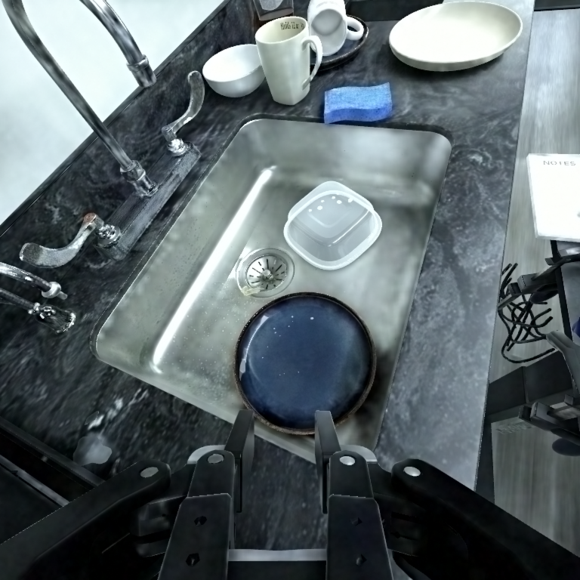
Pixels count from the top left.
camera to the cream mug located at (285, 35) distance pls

Roughly 55.1 centimeters.

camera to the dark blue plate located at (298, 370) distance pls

Roughly 46.3 centimeters.

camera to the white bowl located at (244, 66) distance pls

Roughly 65.7 centimeters.

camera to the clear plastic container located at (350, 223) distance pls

Roughly 53.3 centimeters.

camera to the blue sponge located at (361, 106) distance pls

Roughly 50.8 centimeters.

